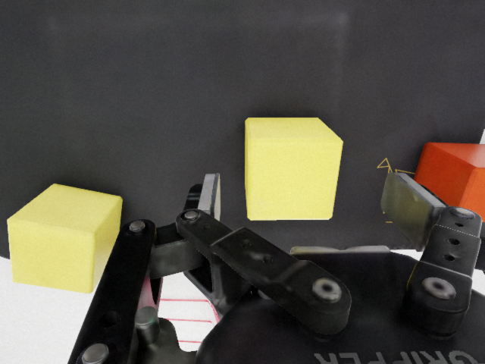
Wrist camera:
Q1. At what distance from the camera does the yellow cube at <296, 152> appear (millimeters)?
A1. 157 millimetres

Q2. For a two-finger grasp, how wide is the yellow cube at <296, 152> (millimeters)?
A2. 51 millimetres

